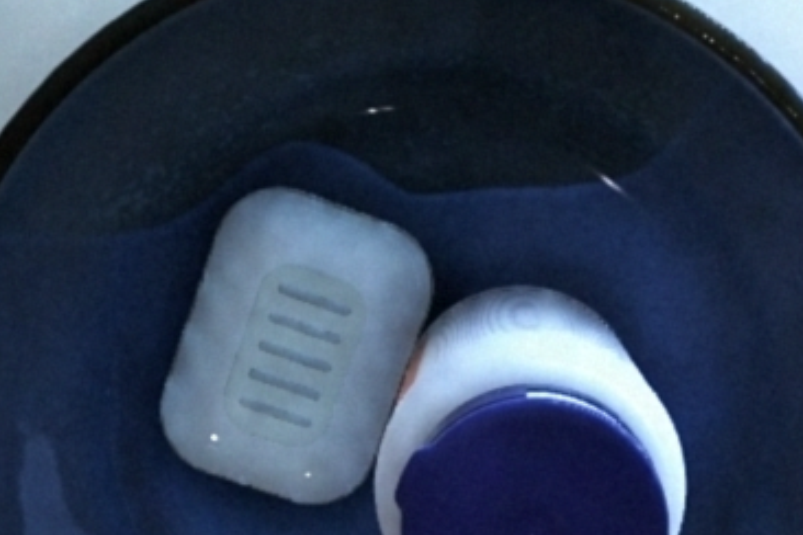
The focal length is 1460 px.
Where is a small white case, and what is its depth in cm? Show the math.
Pixel: (266, 380)
Opposite edges: (249, 486), (345, 206)
Size in pixels = √((345 - 249)² + (486 - 206)²) = 296 px
Physical size ≈ 6.0 cm
Distance from the camera = focal length × physical size / size in pixels = 1460 × 6.0 / 296 = 29.6 cm
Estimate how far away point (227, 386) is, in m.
0.291
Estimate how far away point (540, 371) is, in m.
0.220
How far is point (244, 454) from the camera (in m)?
0.296
